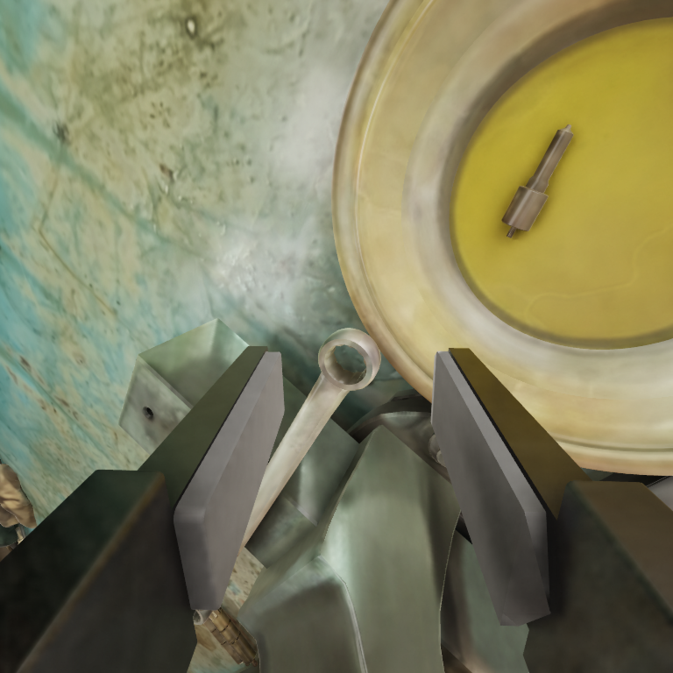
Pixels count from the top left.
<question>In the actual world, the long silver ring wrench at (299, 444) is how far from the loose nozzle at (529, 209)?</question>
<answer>14.7 cm</answer>
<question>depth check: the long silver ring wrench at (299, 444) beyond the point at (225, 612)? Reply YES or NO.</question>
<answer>NO</answer>
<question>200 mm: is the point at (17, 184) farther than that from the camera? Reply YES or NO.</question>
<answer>YES</answer>
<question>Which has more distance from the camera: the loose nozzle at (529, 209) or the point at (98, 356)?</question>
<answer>the point at (98, 356)</answer>
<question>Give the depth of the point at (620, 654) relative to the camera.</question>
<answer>2.7 cm</answer>
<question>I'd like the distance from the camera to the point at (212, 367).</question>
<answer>21.3 cm</answer>
